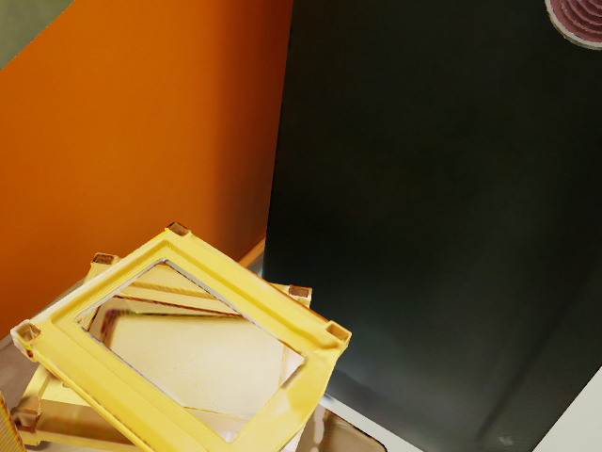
[request] Say how far the surface at column 504, row 136 is from the surface at column 567, row 169.
[reply] roughly 8.7 cm
[request] What depth does the camera see the surface at column 233, row 361 at?
[reply] The surface at column 233, row 361 sits about 79.6 cm away.
[request] From where this photo was taken, how far away is the surface at column 406, row 73?
[reply] 73.9 cm or so.
[request] At what distance from the camera does the surface at column 53, row 431 appear?
[reply] About 64.1 cm.
